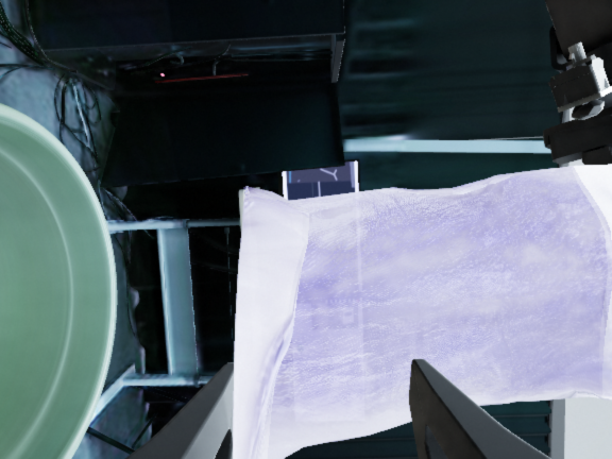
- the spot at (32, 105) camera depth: 149.9 centimetres
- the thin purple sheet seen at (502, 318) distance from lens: 19.2 centimetres
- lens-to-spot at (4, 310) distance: 31.5 centimetres
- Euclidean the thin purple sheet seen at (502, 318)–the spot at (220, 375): 14.5 centimetres
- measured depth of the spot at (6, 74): 138.0 centimetres
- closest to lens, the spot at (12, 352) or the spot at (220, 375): the spot at (220, 375)
